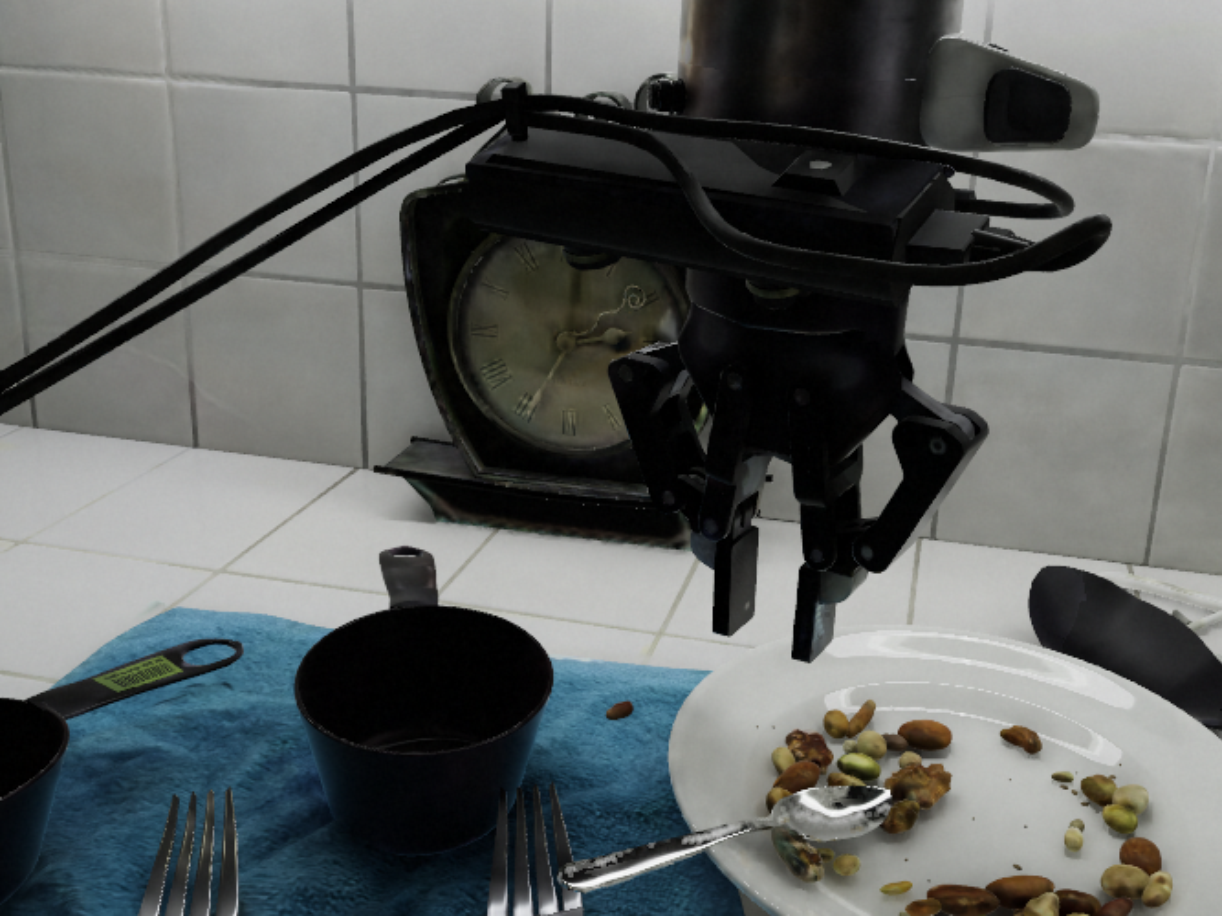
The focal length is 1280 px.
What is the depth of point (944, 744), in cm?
48.7
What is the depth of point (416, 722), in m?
0.488
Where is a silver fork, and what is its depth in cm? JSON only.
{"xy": [229, 896], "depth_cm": 39.3}
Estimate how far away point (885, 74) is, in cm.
36.8
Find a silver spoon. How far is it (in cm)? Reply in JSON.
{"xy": [841, 817], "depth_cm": 44.3}
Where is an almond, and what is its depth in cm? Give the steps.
Position in the image: (973, 896)
Edges: (938, 900), (998, 900)
Apparent size = 998 − 938 = 60 px
Physical size ≈ 1.9 cm
Distance from the camera = focal length × physical size / apparent size = 1280 × 1.9 / 60 = 40.5 cm
